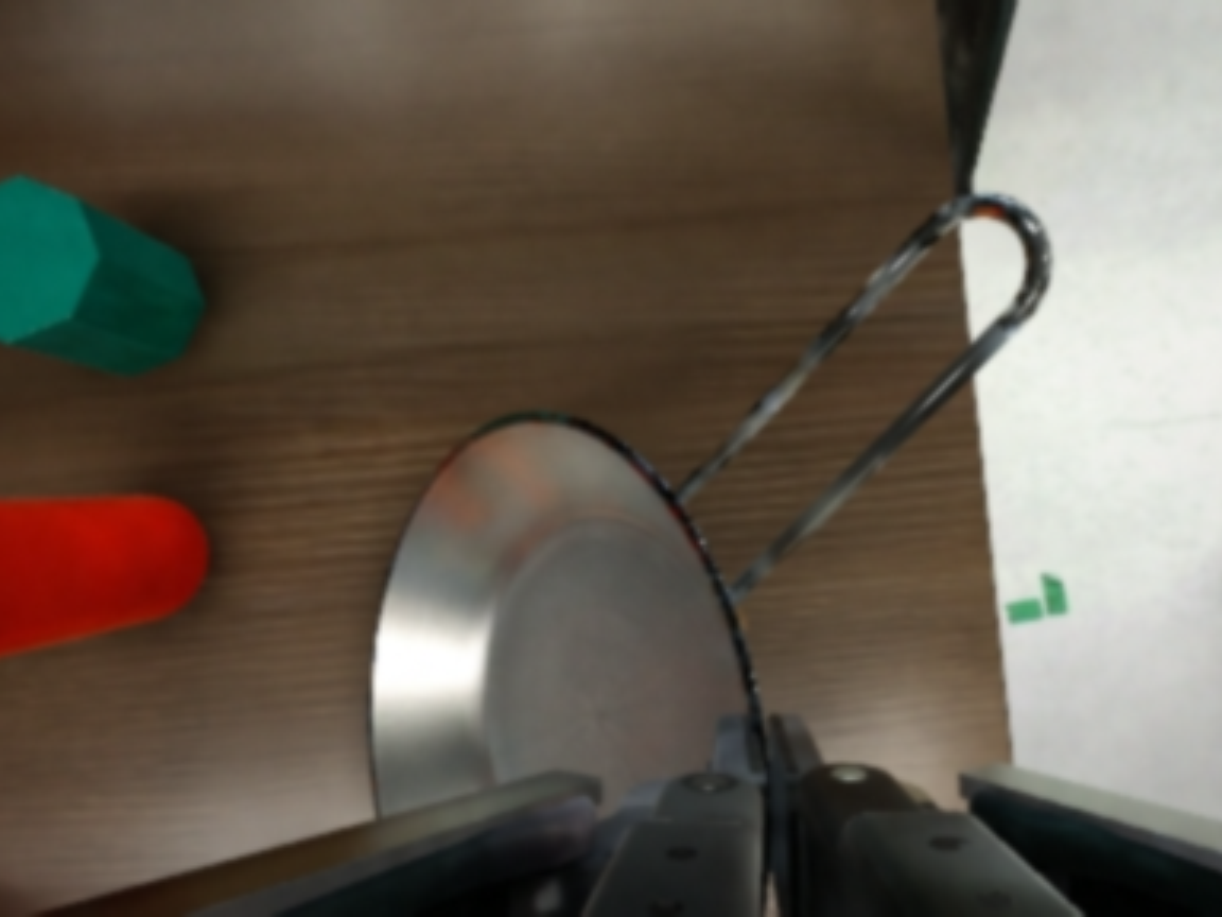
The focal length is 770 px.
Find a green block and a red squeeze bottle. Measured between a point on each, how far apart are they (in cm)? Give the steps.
Green block: pixel (87, 259), depth: about 18.0 cm
Red squeeze bottle: pixel (58, 549), depth: about 16.7 cm
Offset in the image plane: about 6.6 cm
Depth offset = 18.0 - 16.7 = 1.3 cm
Total distance = sqrt(offset in the image plane^2 + depth offset^2) = sqrt(6.6^2 + 1.3^2) = 6.7 cm
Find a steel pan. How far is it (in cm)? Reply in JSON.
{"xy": [555, 638], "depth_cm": 19.1}
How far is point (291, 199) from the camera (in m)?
0.224
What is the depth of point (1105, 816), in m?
0.074
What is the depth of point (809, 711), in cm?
21.3
